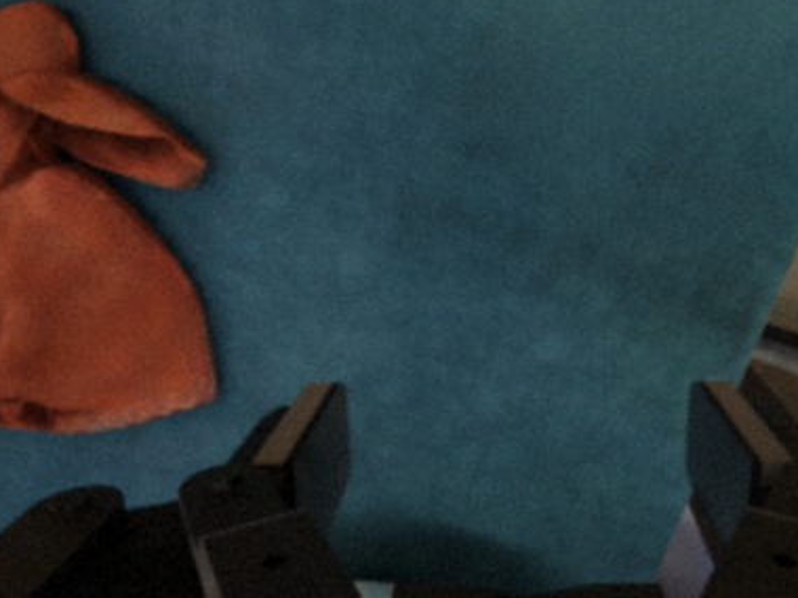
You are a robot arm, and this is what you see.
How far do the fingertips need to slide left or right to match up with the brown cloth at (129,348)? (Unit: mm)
167 mm left
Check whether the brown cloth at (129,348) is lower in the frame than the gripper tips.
No
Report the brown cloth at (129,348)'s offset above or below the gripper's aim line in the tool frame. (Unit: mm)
41 mm down
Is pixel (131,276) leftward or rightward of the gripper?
Left
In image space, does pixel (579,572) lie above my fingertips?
No
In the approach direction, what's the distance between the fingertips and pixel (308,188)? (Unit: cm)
18.2 cm
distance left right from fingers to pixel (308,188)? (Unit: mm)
88 mm left
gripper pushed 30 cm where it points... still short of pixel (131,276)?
No
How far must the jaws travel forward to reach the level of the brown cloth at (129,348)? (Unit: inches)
6.5 in
